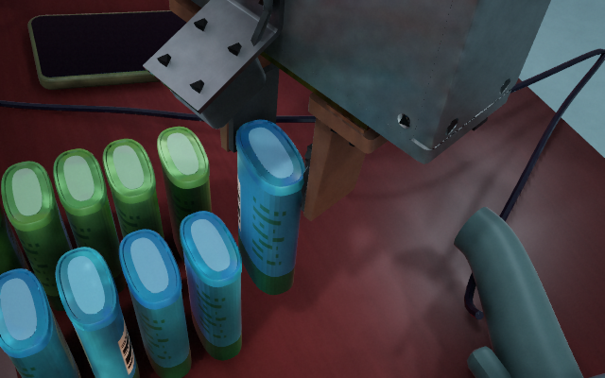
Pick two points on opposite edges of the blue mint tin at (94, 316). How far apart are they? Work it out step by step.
True size ≈ 2.1 cm
Edges: (72, 324), (120, 308)
Apparent size = √((120 − 72)² + (324 − 308)²) = 51 px
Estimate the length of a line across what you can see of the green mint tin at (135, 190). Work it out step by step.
True size ≈ 2.3 cm
Edges: (112, 196), (155, 185)
Apparent size = √((155 − 112)² + (196 − 185)²) = 44 px
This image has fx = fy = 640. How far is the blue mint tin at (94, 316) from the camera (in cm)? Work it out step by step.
Depth = focal length × true size ÷ apparent size = 640 × 2.1 ÷ 51 = 26.4 cm
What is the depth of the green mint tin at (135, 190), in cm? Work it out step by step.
Depth = focal length × true size ÷ apparent size = 640 × 2.3 ÷ 44 = 33.5 cm
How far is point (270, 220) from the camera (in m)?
0.264
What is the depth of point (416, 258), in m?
0.385
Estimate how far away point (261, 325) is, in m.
0.349
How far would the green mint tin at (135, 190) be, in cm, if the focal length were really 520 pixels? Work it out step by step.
Depth = focal length × true size ÷ apparent size = 520 × 2.3 ÷ 44 = 27.2 cm
